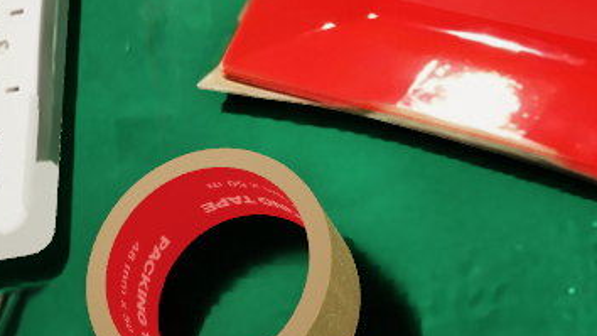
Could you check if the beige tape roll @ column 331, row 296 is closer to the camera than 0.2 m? No.
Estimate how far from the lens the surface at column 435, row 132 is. 0.365 m or so.
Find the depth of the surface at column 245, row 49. Depth: 0.402 m.
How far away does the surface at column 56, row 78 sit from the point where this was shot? Approximately 0.432 m.
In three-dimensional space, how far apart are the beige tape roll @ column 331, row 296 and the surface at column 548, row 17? Somewhere around 0.149 m.
